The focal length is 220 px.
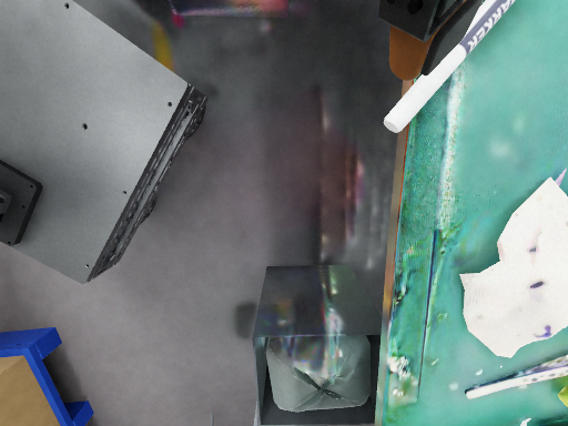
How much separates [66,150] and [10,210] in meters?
0.21

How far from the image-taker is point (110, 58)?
0.47 metres

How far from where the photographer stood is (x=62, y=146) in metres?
0.52

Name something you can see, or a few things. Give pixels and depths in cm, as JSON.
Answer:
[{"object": "thin strip", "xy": [488, 387], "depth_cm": 19.8}]

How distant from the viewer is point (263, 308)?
74.8cm

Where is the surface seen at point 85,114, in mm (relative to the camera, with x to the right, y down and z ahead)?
(-441, -219, 498)

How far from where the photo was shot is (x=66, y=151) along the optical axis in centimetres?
51.8

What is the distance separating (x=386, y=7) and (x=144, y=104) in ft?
1.85

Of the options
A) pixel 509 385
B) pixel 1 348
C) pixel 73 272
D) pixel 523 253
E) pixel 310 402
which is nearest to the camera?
pixel 523 253

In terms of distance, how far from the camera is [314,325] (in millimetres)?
668

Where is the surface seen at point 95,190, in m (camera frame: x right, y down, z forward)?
(-0.455, -0.055, 0.541)

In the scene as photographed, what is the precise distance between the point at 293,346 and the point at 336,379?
159 millimetres

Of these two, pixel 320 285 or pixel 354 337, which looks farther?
pixel 320 285

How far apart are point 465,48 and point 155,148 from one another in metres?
0.56

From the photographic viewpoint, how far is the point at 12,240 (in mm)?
559

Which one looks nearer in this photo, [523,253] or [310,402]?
[523,253]

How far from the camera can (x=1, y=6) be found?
1.463 ft

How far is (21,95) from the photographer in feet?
1.60
